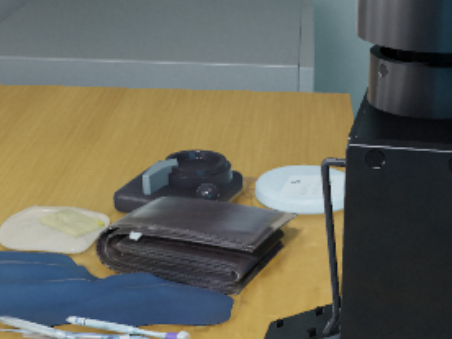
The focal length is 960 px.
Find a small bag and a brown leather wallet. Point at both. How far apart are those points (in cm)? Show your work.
Small bag: pixel (38, 235), depth ≈ 72.8 cm
Brown leather wallet: pixel (230, 230), depth ≈ 69.3 cm
Gap across the image ≈ 15.0 cm
Depth gap = 72.8 - 69.3 = 3.5 cm
Straight-line distance = sqrt(gap across the image^2 + depth gap^2) = sqrt(15.0^2 + 3.5^2) = 15.4 cm
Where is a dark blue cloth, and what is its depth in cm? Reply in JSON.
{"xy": [140, 297], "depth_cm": 65.6}
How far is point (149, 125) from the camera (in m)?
1.002
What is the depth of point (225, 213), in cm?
72.5
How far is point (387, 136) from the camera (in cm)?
27.2
